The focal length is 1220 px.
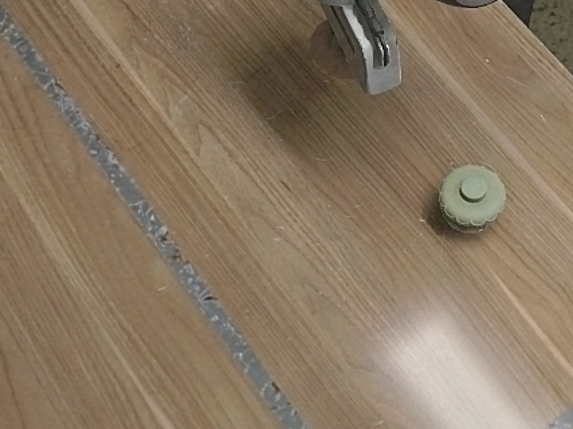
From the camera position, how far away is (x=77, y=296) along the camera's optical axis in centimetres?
123.1

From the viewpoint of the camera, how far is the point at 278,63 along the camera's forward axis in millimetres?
1342

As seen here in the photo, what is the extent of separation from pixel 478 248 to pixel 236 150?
10.79 inches

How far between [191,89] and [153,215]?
155 millimetres

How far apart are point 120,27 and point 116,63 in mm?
49

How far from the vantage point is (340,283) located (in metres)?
1.222

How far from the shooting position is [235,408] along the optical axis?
1.172 metres

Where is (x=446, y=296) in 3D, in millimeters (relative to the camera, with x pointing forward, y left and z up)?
(1210, -158, -81)

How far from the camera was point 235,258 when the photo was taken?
124.1 centimetres

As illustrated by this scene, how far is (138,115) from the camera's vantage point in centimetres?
132.1

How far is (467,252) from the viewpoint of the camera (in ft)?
4.034

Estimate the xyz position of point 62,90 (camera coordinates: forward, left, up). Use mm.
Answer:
(1340, 244, 136)

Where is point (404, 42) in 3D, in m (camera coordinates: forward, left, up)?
(1.346, -0.131, 0.191)

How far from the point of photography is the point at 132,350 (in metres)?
1.203

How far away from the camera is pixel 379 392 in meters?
1.171
